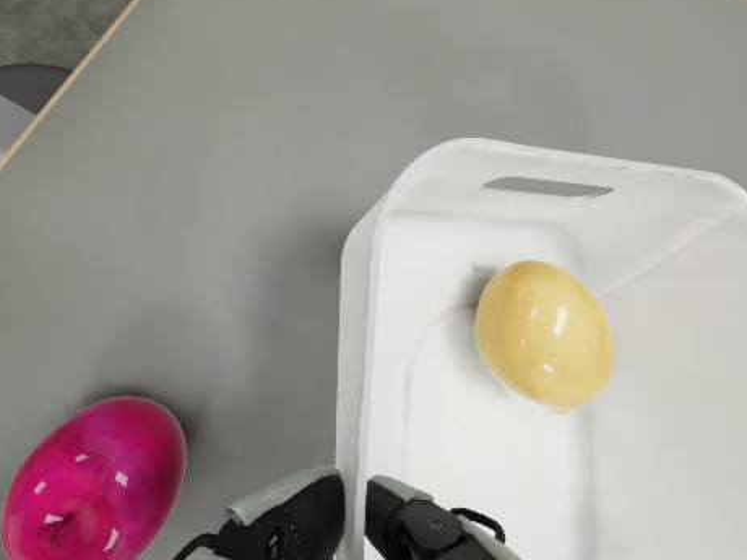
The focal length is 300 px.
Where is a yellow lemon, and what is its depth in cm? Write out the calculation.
Position in the image: (565, 359)
Edges: (500, 382), (590, 292)
Apparent size = √((590 − 500)² + (382 − 292)²) = 127 px
Physical size ≈ 6.6 cm
Depth = focal length × physical size ÷ apparent size = 300 × 6.6 ÷ 127 = 15.6 cm
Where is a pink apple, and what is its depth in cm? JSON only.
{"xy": [90, 458], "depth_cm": 14.3}
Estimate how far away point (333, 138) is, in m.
0.243
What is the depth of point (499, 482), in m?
0.198
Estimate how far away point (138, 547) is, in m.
0.147
